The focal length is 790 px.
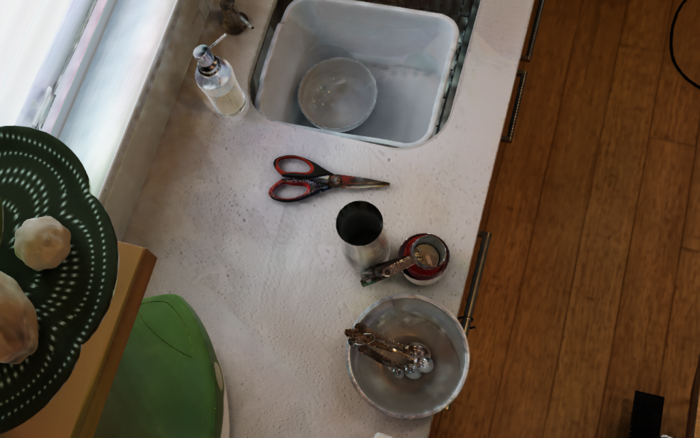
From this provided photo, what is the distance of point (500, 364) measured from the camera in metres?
2.200

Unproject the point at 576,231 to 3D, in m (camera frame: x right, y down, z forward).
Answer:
(0.658, 0.037, 2.300)

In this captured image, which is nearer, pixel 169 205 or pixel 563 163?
pixel 169 205

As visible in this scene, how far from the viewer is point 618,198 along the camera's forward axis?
2.318 m

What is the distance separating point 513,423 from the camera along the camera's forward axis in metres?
2.145

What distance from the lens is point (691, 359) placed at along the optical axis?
7.044 ft

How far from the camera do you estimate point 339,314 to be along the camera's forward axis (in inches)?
53.60

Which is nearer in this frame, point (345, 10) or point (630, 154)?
point (345, 10)

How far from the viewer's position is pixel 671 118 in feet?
7.813

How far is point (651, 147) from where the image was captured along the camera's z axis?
2.359 meters

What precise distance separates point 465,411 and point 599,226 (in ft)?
2.170

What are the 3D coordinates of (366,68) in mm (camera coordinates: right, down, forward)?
(36, -318, 1679)

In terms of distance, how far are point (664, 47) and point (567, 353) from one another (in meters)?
1.016

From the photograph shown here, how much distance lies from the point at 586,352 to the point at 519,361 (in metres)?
0.183

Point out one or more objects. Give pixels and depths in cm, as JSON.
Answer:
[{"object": "clear soap dispenser", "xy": [225, 89], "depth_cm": 141.3}, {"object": "measuring cup", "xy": [428, 254], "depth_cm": 134.7}, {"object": "round bowl", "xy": [341, 89], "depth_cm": 174.1}, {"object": "tall metal container", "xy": [357, 231], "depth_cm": 139.5}, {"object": "scissors", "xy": [320, 172], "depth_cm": 143.9}, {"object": "beige lumpy ball", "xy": [50, 244], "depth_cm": 71.0}]

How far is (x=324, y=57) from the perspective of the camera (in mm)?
1785

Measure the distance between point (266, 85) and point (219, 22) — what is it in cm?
15.9

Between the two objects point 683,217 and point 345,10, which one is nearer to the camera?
point 345,10
